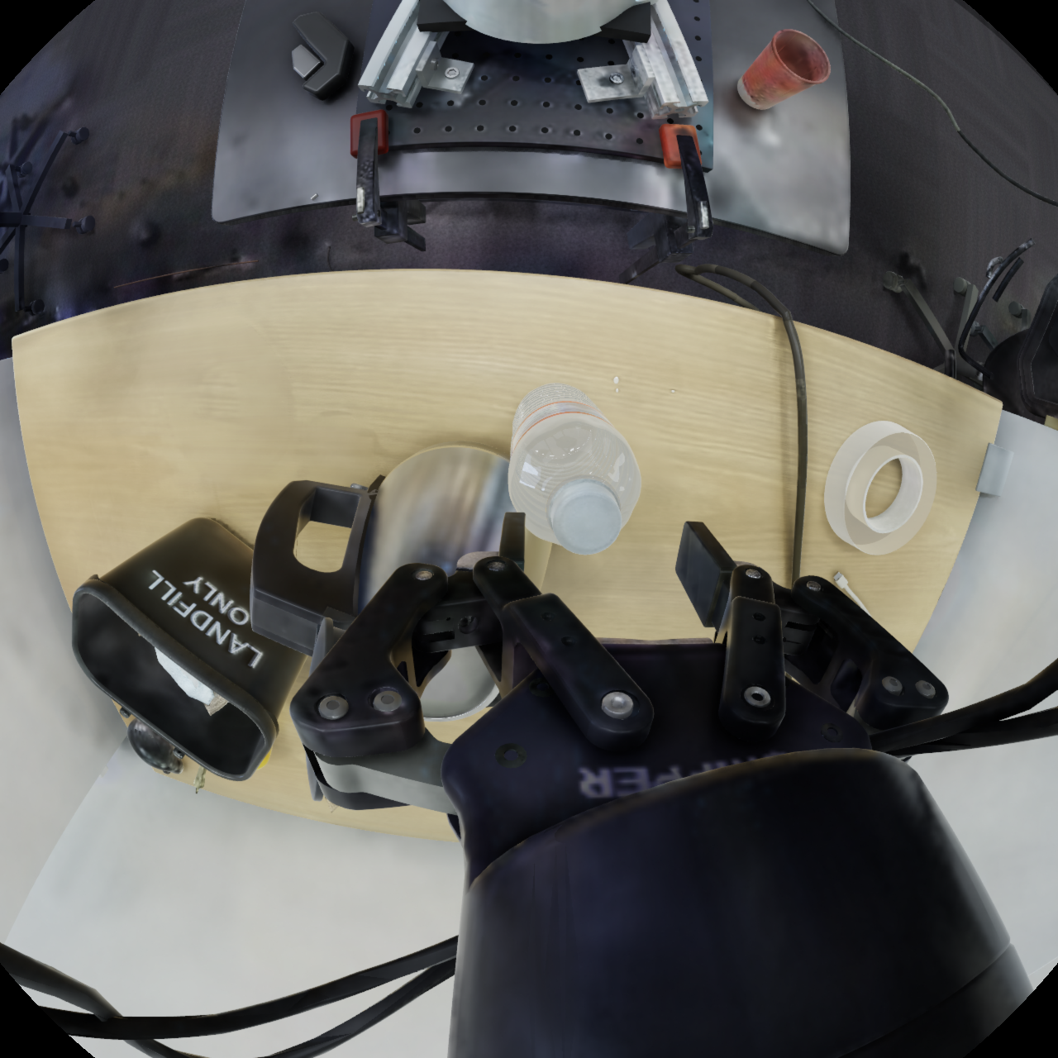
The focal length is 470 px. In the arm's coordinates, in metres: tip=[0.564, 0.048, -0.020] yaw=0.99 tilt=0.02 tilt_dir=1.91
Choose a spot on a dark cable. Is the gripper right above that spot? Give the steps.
Dark cable: pixel (801, 495)
Going straight down, the gripper lands at: (599, 528)
Offset right in the image ≈ 0.210 m
Offset up in the image ≈ -0.037 m (measured in the arm's xy plane; from this camera angle, the point appears above the landing spot)
Image right, in the arm's axes = (cos(yaw), sin(yaw)) = (cos(0.99), sin(0.99)) = (0.549, 0.836)
Image up, in the arm's axes = (-sin(yaw), cos(yaw)) = (-0.836, 0.549)
Move = offset right × image right + offset up × image up = 0.210 × (0.549, 0.836) + (-0.037) × (-0.836, 0.549) = (0.146, 0.155) m
Goal = tip + move = (0.564, 0.048) + (0.146, 0.155) = (0.710, 0.203) m
Length of the move = √(0.146² + 0.155²) = 0.213 m
Lined up (within 0.02 m)? 0.213 ≥ 0.02, so no
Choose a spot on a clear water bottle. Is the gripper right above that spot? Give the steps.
Clear water bottle: pixel (548, 443)
Going straight down, the gripper lands at: (599, 528)
Offset right in the image ≈ -0.018 m
Offset up in the image ≈ 0.023 m
Image right, in the arm's axes = (cos(yaw), sin(yaw)) = (cos(0.99), sin(0.99)) = (0.549, 0.836)
Image up, in the arm's axes = (-sin(yaw), cos(yaw)) = (-0.836, 0.549)
Move = offset right × image right + offset up × image up = -0.018 × (0.549, 0.836) + 0.023 × (-0.836, 0.549) = (-0.029, -0.002) m
Goal = tip + move = (0.564, 0.048) + (-0.029, -0.002) = (0.535, 0.046) m
Length of the move = √((-0.029)² + (-0.002)²) = 0.029 m
Lined up (within 0.02 m)? 0.029 ≥ 0.02, so no
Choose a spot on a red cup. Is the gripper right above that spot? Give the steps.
Red cup: pixel (791, 64)
Going straight down, the gripper lands at: (599, 528)
Offset right in the image ≈ 0.174 m
Offset up in the image ≈ 0.347 m
Image right, in the arm's axes = (cos(yaw), sin(yaw)) = (cos(0.99), sin(0.99)) = (0.549, 0.836)
Image up, in the arm's axes = (-sin(yaw), cos(yaw)) = (-0.836, 0.549)
Move = offset right × image right + offset up × image up = 0.174 × (0.549, 0.836) + 0.347 × (-0.836, 0.549) = (-0.195, 0.336) m
Goal = tip + move = (0.564, 0.048) + (-0.195, 0.336) = (0.369, 0.384) m
Length of the move = √((-0.195)² + 0.336²) = 0.388 m
Lined up (within 0.02 m)? 0.388 ≥ 0.02, so no
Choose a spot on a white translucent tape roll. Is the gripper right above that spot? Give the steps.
White translucent tape roll: pixel (881, 440)
Going straight down, the gripper lands at: (599, 528)
Offset right in the image ≈ 0.282 m
Offset up in the image ≈ 0.022 m
Image right, in the arm's axes = (cos(yaw), sin(yaw)) = (cos(0.99), sin(0.99)) = (0.549, 0.836)
Image up, in the arm's axes = (-sin(yaw), cos(yaw)) = (-0.836, 0.549)
Move = offset right × image right + offset up × image up = 0.282 × (0.549, 0.836) + 0.022 × (-0.836, 0.549) = (0.136, 0.248) m
Goal = tip + move = (0.564, 0.048) + (0.136, 0.248) = (0.700, 0.296) m
Length of the move = √(0.136² + 0.248²) = 0.283 m
Lined up (within 0.02 m)? 0.283 ≥ 0.02, so no
